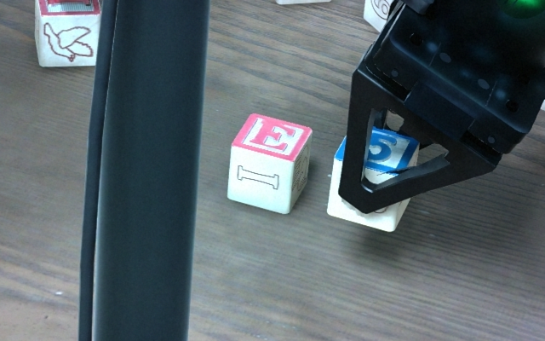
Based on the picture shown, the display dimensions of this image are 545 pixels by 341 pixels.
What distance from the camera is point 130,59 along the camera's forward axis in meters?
0.507

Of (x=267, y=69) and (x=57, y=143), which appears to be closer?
(x=57, y=143)

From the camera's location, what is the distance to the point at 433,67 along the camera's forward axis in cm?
82.2

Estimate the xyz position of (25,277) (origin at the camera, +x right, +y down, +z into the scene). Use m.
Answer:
(-0.106, 0.046, 0.931)

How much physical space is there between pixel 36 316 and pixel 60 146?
12.4 centimetres

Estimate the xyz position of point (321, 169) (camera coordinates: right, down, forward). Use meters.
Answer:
(0.023, -0.001, 1.013)

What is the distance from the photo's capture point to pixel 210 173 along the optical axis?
3.293 feet

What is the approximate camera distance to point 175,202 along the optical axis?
0.532 meters

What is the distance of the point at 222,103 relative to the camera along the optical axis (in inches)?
41.38

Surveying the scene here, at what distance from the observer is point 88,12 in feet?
3.449

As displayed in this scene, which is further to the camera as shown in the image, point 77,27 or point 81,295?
point 77,27

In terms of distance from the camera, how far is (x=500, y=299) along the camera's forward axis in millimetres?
945

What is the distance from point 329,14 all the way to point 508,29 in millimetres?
307

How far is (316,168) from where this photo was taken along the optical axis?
39.91 inches

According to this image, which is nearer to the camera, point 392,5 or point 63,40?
point 392,5

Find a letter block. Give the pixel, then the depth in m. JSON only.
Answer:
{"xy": [272, 157], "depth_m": 0.966}

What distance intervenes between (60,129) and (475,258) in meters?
0.207
